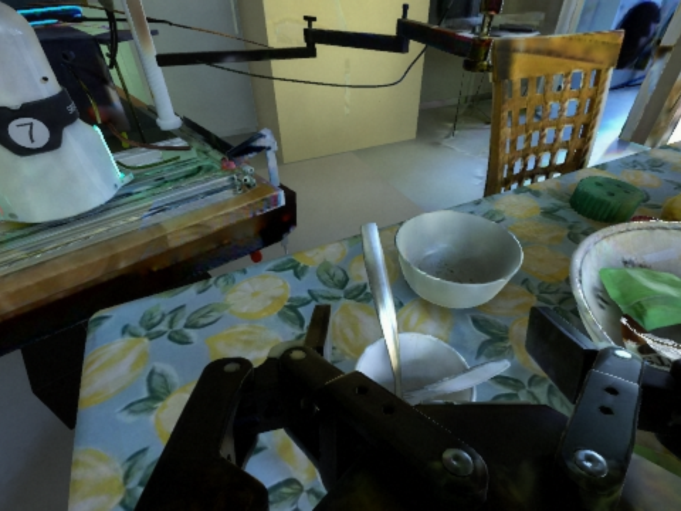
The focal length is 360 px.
* **the white plastic knife at column 490, row 369 camera depth:** 214 mm
* **the chair at column 514, row 66 to the surface at column 288, row 290 straight line:** 747 mm
* **direct distance the surface at column 185, row 437–the light green packet at column 632, row 284:** 472 mm
